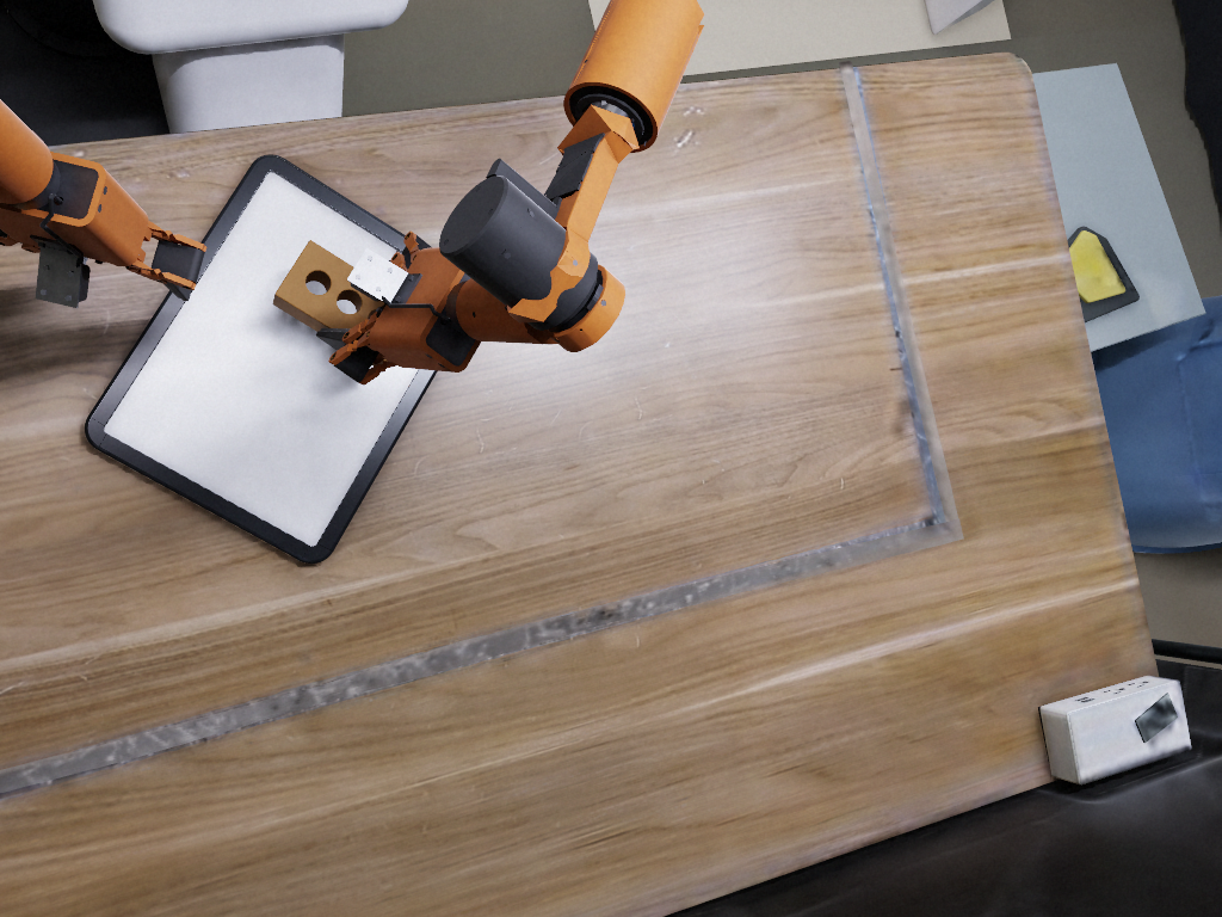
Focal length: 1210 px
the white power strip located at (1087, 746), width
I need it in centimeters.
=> 8.2 centimetres.
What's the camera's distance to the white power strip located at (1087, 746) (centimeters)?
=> 116.8 centimetres.
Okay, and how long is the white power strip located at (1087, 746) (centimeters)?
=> 14.6 centimetres.
